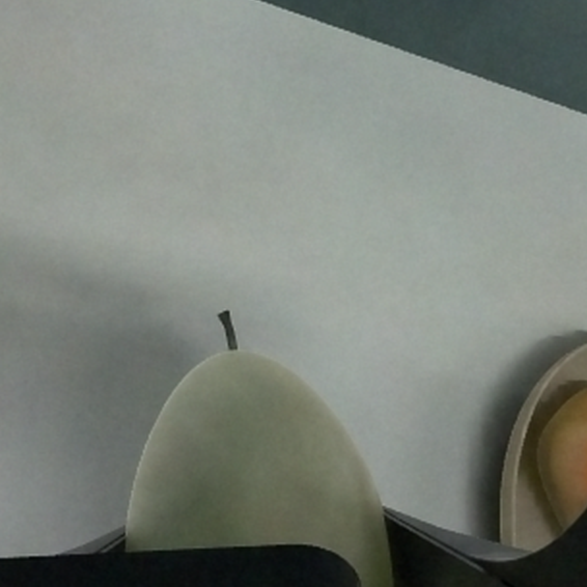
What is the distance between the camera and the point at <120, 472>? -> 24.5 centimeters
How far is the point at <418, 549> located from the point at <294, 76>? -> 27.9 centimeters
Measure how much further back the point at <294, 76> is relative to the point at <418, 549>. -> 19.9 centimeters
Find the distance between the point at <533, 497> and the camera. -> 31.6 centimeters
